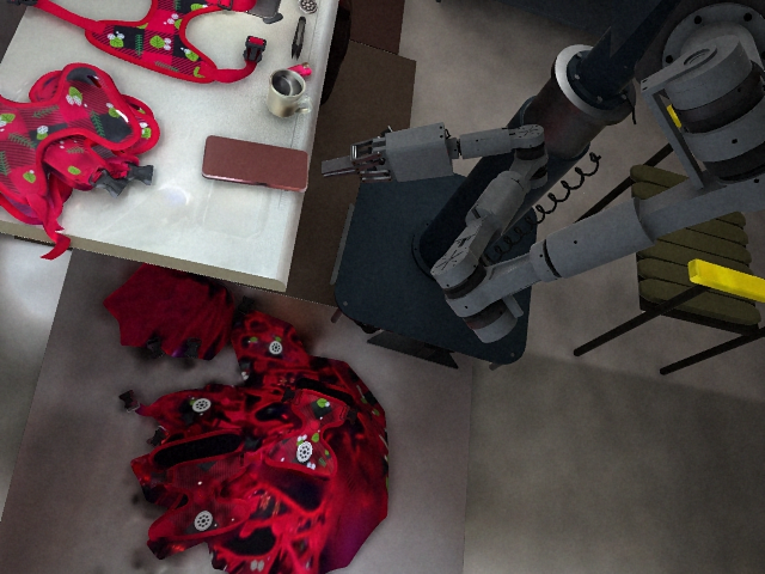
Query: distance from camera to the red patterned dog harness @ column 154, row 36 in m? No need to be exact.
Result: 1.12
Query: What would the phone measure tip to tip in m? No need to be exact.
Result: 0.17
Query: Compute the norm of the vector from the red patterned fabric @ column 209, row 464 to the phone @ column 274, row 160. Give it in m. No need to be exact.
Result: 0.79
